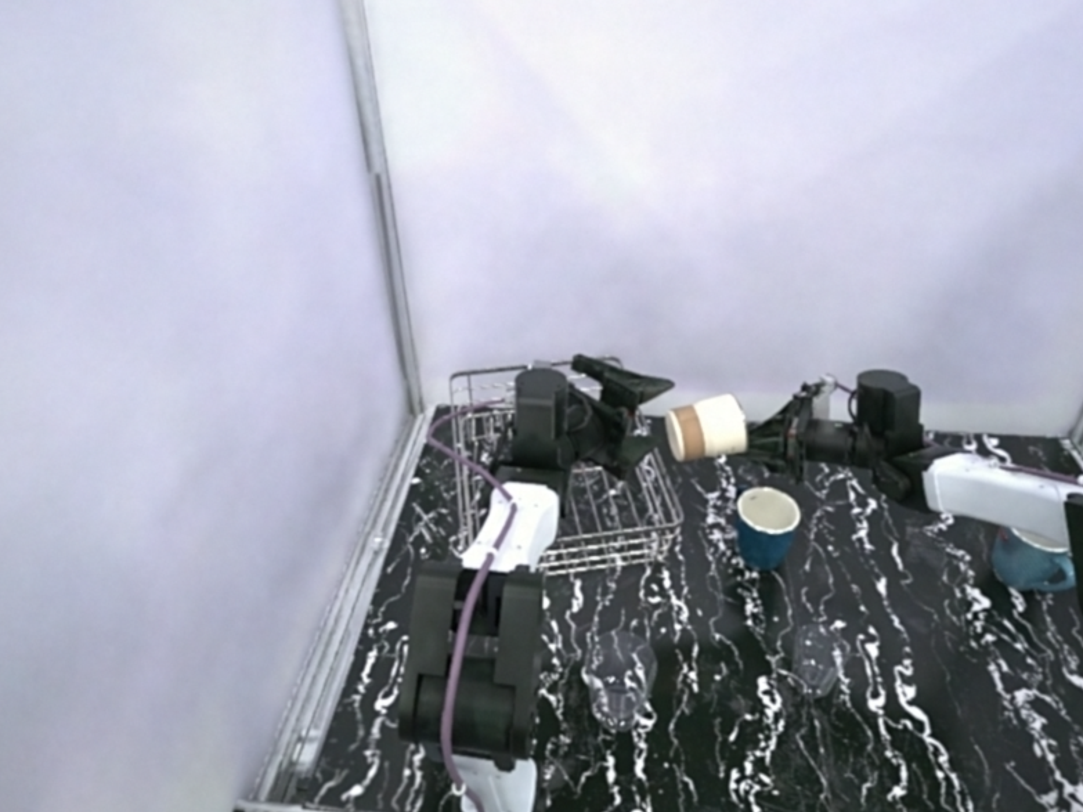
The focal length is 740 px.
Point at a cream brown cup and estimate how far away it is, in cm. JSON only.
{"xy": [701, 422], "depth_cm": 92.3}
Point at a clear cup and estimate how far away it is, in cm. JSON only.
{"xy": [819, 650], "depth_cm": 94.1}
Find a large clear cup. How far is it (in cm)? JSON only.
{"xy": [618, 661], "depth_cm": 92.7}
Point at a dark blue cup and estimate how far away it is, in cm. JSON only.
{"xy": [768, 544], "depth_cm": 103.0}
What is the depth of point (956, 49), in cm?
101.9
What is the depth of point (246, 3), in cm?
79.2
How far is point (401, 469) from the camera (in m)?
1.33
